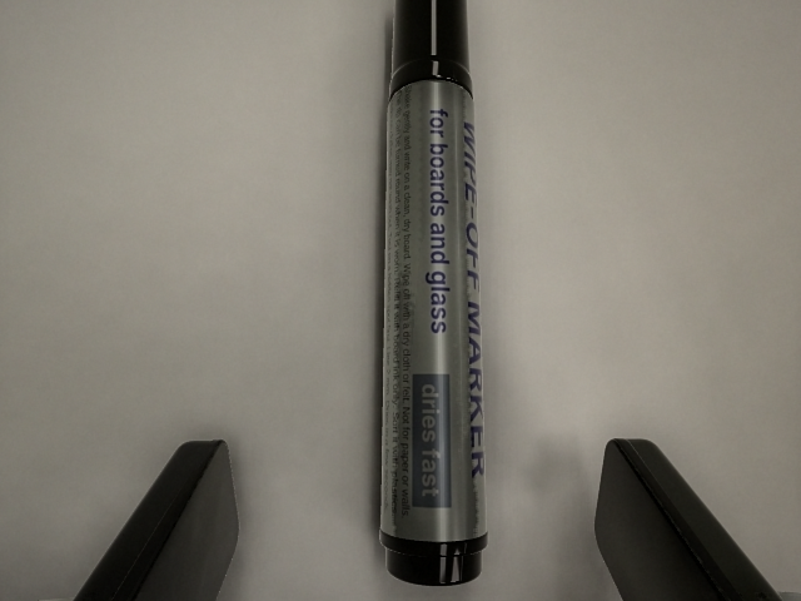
You're looking through the wrist camera. How would you move to aim straight at the surface at (84, 470)?
Answer: Shift 6.6 cm to the left and 0.7 cm down.
pointing at the surface at (566, 289): required horizontal and vertical move
Answer: Slide 3.3 cm to the right and 2.5 cm up.
Please give the three-axis offset from the jaws to the surface at (790, 381).
Answer: Move 7.8 cm to the right, 0.8 cm up and 1.7 cm forward.
How far should I advance the hand so its fingertips are level with the surface at (84, 470)?
Answer: About 0.8 cm.
Along the gripper's forward direction, how far do the fingertips have left to the surface at (566, 289)?
Answer: About 2.7 cm along the axis.
